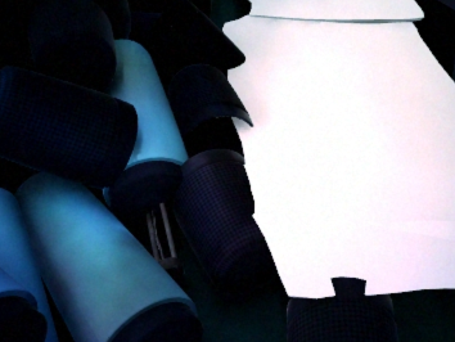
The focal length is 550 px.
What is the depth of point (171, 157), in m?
0.213
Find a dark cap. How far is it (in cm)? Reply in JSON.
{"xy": [10, 129], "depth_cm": 18.2}
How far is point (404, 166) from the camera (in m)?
0.235
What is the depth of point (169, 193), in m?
0.212
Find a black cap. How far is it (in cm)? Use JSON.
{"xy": [215, 175], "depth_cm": 20.8}
